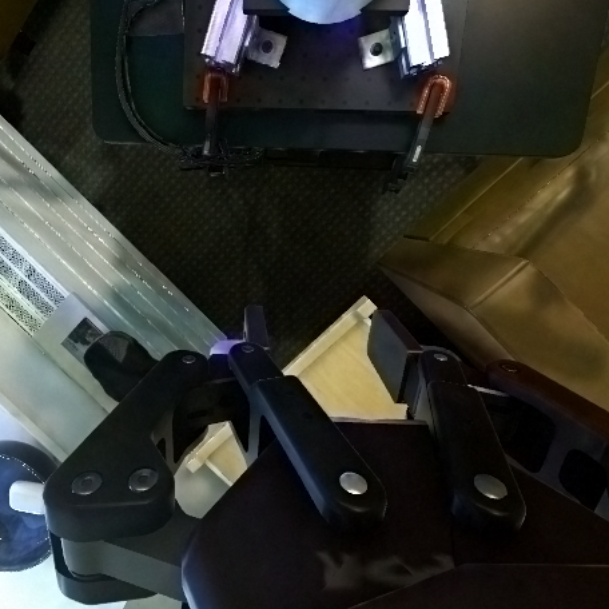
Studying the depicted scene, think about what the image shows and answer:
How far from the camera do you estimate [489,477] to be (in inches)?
3.17

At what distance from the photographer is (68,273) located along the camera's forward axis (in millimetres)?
694

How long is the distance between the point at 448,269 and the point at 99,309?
0.64 meters

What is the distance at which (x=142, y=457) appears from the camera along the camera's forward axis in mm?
77

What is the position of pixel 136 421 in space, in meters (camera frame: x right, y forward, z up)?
(-0.039, 0.086, -0.027)

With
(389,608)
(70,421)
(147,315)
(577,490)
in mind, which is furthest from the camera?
(147,315)

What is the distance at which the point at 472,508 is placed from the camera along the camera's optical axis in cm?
7.5

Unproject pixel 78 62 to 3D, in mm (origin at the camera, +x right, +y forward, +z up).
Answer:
(-715, 1110, 757)

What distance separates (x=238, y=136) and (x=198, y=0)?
0.516 feet

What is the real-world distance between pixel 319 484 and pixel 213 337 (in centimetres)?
101.1

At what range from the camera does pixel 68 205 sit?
91.2cm

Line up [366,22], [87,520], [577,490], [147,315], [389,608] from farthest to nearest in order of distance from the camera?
[147,315] > [366,22] > [577,490] > [87,520] > [389,608]

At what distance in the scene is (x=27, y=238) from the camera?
662 mm

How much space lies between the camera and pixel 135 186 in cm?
119.6

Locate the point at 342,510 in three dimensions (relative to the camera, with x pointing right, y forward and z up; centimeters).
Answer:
(0.5, 6.9, -3.4)

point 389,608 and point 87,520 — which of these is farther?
point 87,520

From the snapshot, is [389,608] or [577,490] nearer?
[389,608]

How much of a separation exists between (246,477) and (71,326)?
71.8 cm

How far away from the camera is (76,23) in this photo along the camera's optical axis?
1087 millimetres

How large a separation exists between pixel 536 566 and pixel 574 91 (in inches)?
23.70

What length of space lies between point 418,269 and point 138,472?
0.83m

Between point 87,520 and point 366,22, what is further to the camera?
point 366,22

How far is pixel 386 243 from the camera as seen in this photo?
50.11 inches
